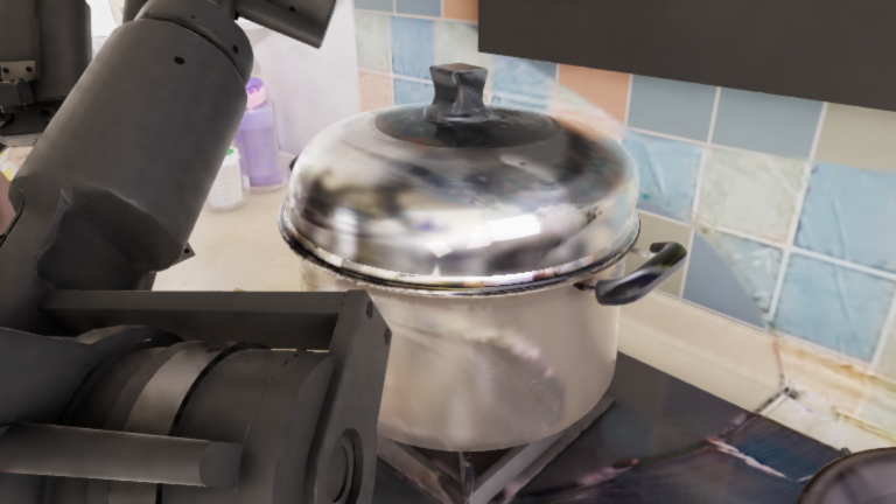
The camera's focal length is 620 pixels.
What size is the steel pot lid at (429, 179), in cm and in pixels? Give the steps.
Actual size: about 26.4 cm
Endpoints: (289, 179), (639, 179)
Size in pixels = 639 - 289 = 350 px
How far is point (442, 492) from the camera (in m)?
0.516
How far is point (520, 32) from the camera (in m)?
0.738
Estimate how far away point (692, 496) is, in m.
0.529
